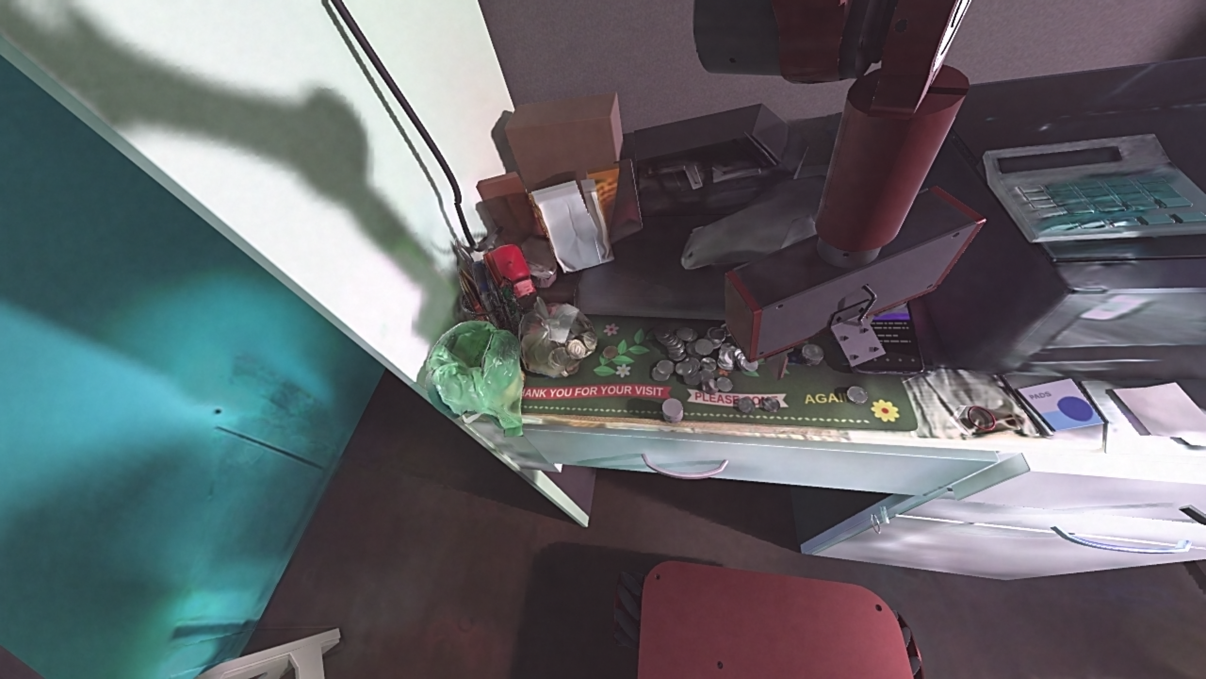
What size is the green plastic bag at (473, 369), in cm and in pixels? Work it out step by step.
Physical size ≈ 13.1 cm
Endpoints: (472, 320), (474, 419)
Apparent size = √((474 − 472)² + (419 − 320)²) = 99 px
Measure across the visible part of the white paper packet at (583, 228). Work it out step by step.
Physical size ≈ 9.1 cm
Endpoints: (547, 238), (604, 223)
Apparent size = √((604 − 547)² + (238 − 223)²) = 59 px
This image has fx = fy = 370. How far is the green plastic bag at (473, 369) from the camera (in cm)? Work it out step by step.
Depth = focal length × physical size ÷ apparent size = 370 × 13.1 ÷ 99 = 49.0 cm
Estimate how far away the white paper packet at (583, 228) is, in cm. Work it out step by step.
Depth = focal length × physical size ÷ apparent size = 370 × 9.1 ÷ 59 = 57.1 cm
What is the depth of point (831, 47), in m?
0.153
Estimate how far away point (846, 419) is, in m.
0.446
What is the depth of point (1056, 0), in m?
0.510
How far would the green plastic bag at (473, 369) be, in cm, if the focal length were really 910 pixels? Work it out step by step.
Depth = focal length × physical size ÷ apparent size = 910 × 13.1 ÷ 99 = 120.4 cm
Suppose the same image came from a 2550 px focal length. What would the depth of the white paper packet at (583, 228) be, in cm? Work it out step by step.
Depth = focal length × physical size ÷ apparent size = 2550 × 9.1 ÷ 59 = 393.3 cm
